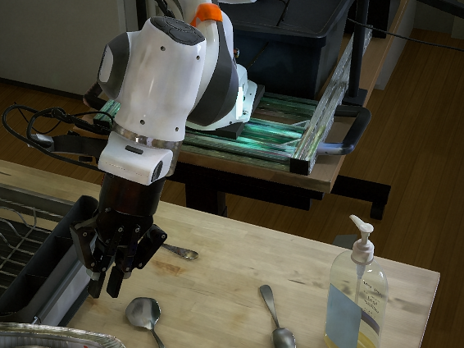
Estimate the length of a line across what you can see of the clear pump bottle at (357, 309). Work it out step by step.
Real size ≈ 9.7 cm
Edges: (326, 305), (385, 313)
Apparent size = √((385 − 326)² + (313 − 305)²) = 60 px
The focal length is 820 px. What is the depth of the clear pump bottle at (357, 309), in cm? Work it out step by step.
Depth = focal length × real size / apparent size = 820 × 9.7 / 60 = 132.6 cm
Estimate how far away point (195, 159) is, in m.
1.797
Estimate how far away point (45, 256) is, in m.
1.351
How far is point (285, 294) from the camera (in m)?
1.449
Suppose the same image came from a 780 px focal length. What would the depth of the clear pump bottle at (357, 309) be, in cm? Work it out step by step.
Depth = focal length × real size / apparent size = 780 × 9.7 / 60 = 126.1 cm
